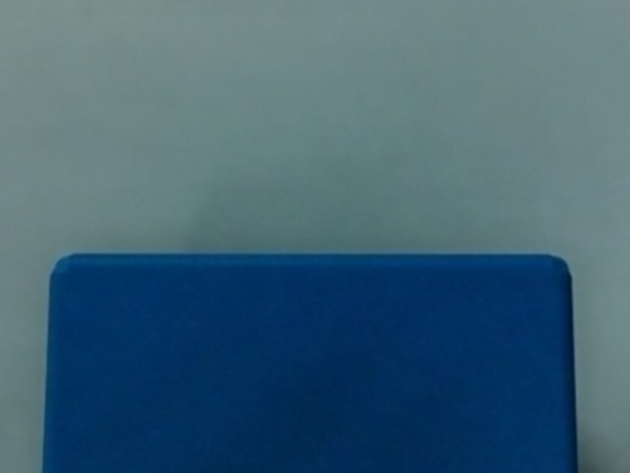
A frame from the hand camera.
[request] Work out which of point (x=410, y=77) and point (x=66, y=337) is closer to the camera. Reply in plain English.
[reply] Point (x=66, y=337).
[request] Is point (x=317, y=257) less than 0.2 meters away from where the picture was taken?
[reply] yep
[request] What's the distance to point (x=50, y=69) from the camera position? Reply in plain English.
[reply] It's roughly 0.142 meters from the lens.
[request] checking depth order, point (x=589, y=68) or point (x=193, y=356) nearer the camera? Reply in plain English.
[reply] Closer: point (x=193, y=356)
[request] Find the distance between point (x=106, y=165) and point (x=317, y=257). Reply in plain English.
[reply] Around 0.064 meters, point to point.
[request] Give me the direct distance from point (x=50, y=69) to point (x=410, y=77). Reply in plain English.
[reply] Around 0.054 meters.
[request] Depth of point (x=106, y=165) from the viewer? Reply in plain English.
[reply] Depth: 0.139 meters.
